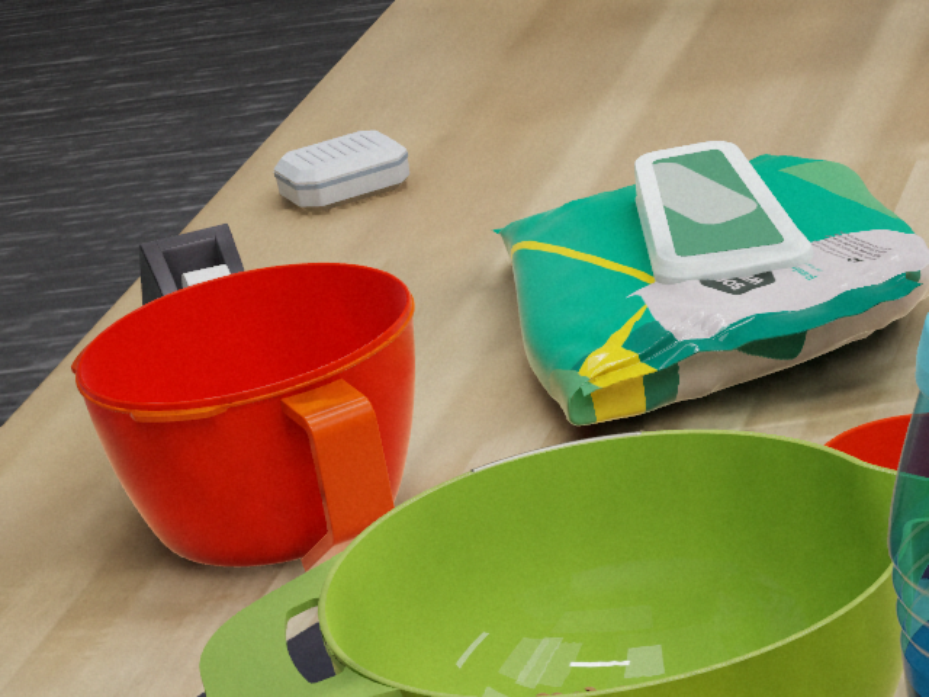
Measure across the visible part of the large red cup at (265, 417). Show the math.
Physical span: about 12.4 cm
Edge pixels: (89, 417), (411, 417)
Apparent span = 411 - 89 = 322 px
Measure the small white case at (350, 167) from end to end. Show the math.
Physical span: about 6.8 cm
Edge pixels: (278, 189), (407, 151)
Apparent span = sqrt((407 - 278)^2 + (189 - 151)^2) = 134 px
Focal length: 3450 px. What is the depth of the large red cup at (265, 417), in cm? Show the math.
Depth = focal length * physical span / apparent span = 3450 * 12.4 / 322 = 132.9 cm
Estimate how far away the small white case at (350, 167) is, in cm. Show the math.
Depth = focal length * physical span / apparent span = 3450 * 6.8 / 134 = 175.1 cm
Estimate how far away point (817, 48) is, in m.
1.84
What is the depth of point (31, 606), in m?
1.34
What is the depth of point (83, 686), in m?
1.27
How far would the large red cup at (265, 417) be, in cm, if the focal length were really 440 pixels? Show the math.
Depth = focal length * physical span / apparent span = 440 * 12.4 / 322 = 16.9 cm
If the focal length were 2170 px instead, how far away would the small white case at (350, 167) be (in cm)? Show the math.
Depth = focal length * physical span / apparent span = 2170 * 6.8 / 134 = 110.1 cm
